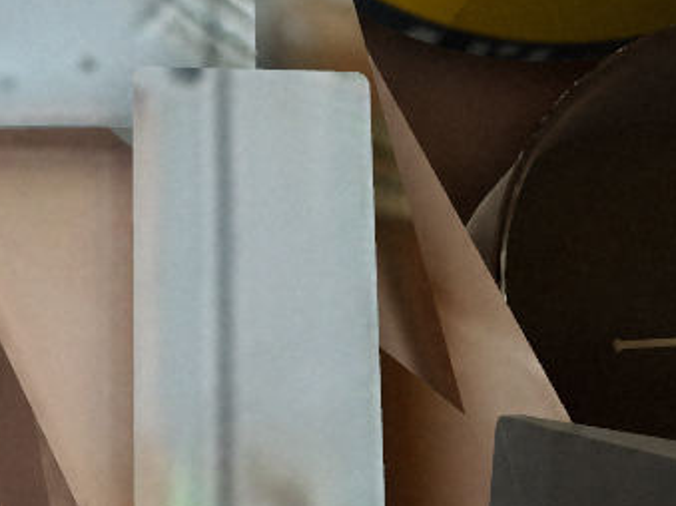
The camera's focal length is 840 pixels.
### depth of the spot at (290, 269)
Around 10.7 centimetres.

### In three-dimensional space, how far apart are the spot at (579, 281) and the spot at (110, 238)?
Around 11.3 centimetres.

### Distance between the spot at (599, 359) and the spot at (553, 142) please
Around 4.9 centimetres.

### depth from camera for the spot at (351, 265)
Around 10.7 centimetres.

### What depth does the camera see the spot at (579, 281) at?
Around 19.1 centimetres.

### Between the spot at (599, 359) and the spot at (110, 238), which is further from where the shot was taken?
The spot at (599, 359).

